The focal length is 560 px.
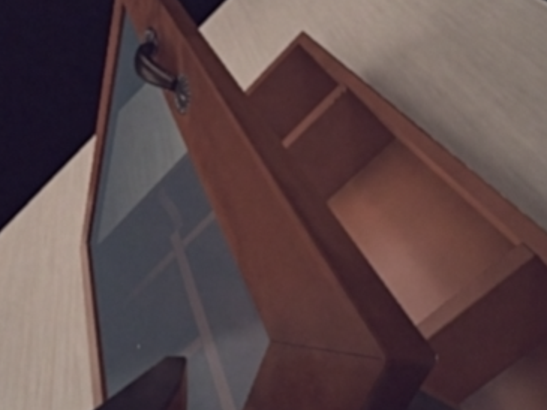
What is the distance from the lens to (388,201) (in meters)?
0.28

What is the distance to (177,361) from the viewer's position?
0.10 metres

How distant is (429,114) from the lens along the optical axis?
0.30 meters

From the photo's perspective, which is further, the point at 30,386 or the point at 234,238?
the point at 30,386

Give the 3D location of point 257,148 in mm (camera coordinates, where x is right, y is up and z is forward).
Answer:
(-3, 11, 106)

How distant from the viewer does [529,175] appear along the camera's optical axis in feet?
0.81

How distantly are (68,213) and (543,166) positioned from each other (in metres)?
0.44

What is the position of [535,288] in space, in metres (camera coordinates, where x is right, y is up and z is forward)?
(0.082, -0.026, 0.189)

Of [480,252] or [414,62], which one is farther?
[414,62]

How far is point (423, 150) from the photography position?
0.735 ft

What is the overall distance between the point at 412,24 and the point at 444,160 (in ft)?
0.52

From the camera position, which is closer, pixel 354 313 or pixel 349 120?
pixel 354 313

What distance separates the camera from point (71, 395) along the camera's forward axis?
38.6 centimetres

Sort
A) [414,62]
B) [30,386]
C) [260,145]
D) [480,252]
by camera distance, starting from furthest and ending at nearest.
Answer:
[30,386], [414,62], [480,252], [260,145]

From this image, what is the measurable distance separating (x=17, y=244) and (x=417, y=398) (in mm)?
599

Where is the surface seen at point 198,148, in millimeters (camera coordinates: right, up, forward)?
(-19, 14, 137)

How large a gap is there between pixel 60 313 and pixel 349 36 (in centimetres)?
31.7

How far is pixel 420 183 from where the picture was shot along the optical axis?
0.28 meters

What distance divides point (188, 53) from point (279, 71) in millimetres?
183

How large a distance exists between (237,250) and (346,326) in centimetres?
4.0

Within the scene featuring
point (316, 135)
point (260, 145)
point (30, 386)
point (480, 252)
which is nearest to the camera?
point (260, 145)

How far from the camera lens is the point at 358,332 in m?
0.07

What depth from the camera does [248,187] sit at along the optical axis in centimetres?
10.7
